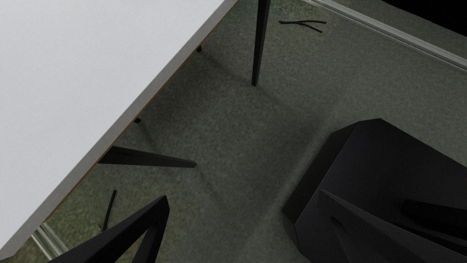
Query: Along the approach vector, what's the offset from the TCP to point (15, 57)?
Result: 17.6 centimeters.
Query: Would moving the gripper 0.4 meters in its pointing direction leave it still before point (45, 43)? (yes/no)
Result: No.
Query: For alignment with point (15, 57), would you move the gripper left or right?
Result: Left.
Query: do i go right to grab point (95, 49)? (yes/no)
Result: No.
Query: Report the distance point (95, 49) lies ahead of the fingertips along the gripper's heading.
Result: 17.5 centimeters.
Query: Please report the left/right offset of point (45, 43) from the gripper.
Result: Left by 29.2 centimeters.
